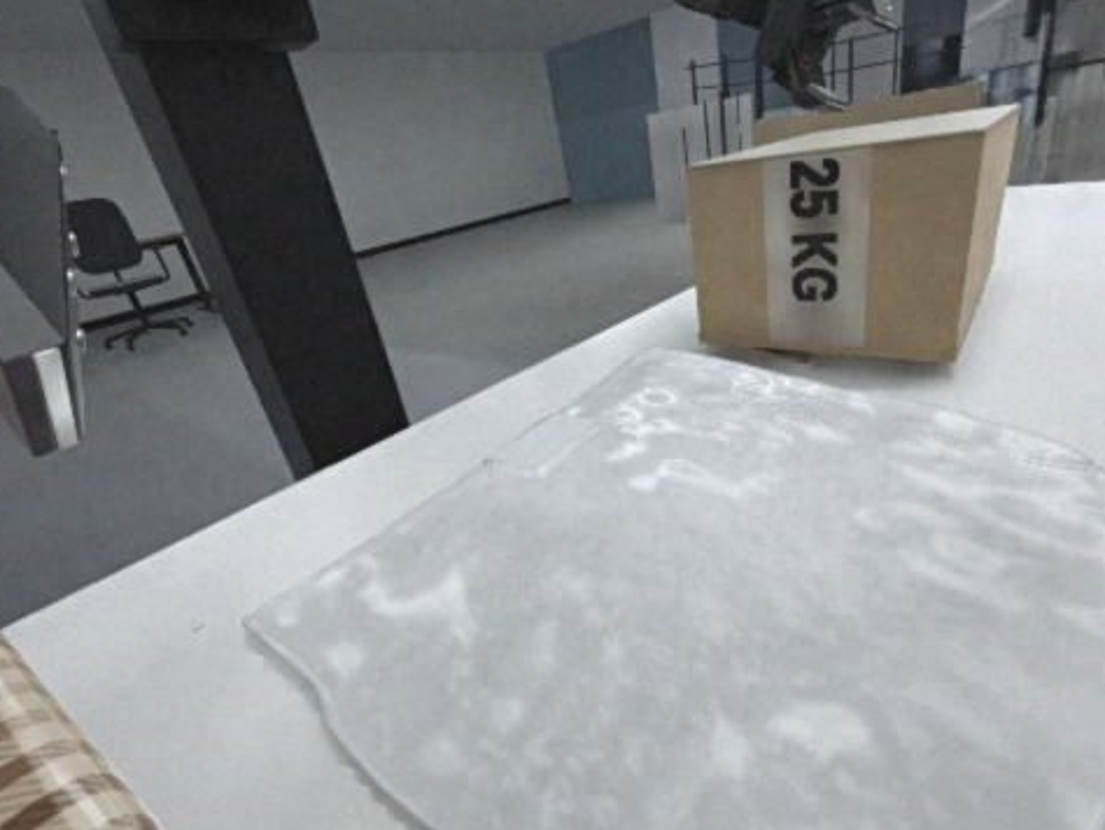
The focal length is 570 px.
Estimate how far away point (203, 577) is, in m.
0.229
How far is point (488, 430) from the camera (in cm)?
31.3
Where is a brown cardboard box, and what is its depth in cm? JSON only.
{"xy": [840, 250], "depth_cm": 28.9}
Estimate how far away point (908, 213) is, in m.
0.265
